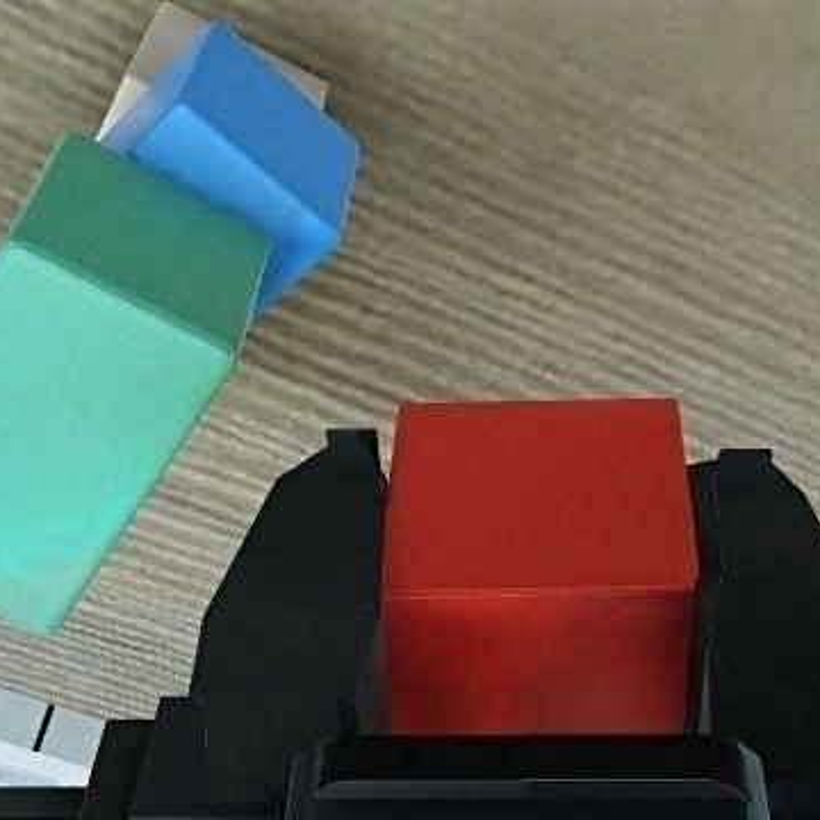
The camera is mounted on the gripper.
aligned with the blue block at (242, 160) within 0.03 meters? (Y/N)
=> N
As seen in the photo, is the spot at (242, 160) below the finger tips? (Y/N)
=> N
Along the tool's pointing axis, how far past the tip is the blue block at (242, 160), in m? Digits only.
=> 0.059
